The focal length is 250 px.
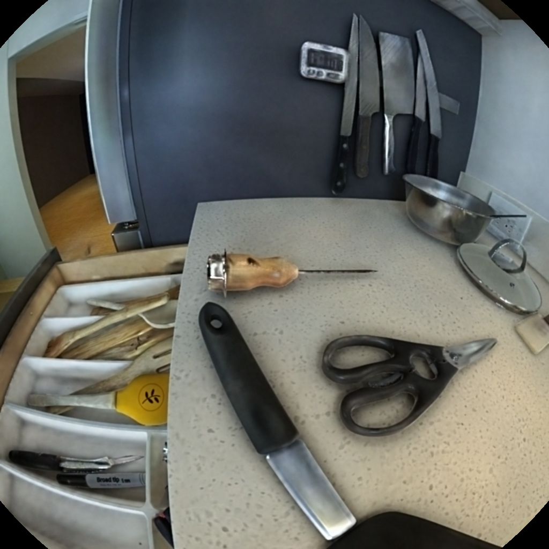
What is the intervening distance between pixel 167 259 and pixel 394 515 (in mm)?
480

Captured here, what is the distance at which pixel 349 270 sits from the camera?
0.25 m

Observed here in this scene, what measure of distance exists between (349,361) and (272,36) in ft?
1.55

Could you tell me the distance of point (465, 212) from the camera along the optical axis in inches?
10.93

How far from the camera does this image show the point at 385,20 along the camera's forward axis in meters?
0.25

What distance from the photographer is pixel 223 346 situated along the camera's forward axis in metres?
0.16

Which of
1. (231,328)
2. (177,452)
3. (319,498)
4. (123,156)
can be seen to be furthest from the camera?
(123,156)

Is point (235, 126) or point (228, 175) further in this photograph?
point (228, 175)

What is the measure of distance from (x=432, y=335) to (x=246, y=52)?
1.544 feet

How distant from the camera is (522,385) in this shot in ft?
0.43

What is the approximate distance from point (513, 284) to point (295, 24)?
518 millimetres

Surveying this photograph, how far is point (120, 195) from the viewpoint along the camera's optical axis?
399 millimetres

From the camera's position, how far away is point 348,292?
0.24m

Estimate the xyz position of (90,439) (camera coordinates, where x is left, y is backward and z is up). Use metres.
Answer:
(0.246, -0.208, -0.220)

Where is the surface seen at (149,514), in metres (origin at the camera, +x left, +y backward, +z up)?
(0.119, -0.131, -0.229)

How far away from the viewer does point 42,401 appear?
8.25 inches

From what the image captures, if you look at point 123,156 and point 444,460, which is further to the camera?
point 123,156
